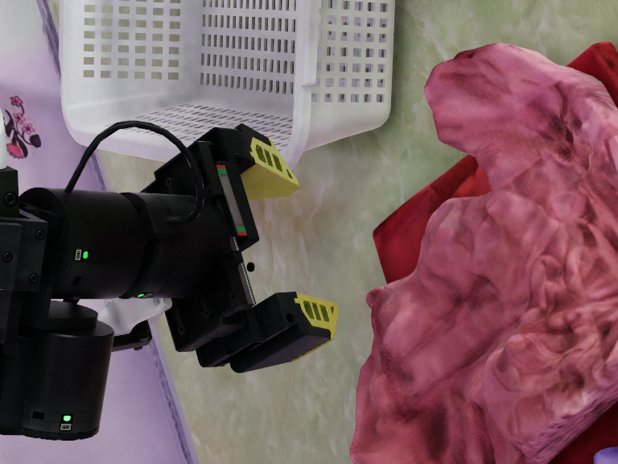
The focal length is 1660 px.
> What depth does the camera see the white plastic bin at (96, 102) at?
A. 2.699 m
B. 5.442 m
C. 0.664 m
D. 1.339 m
D.
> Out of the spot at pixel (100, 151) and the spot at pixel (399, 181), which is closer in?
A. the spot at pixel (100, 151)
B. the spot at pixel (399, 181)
B.
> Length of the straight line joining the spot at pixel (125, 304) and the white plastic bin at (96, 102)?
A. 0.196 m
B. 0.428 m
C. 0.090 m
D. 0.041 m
B.
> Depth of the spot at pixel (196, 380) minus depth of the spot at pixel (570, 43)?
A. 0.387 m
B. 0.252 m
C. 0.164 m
A.
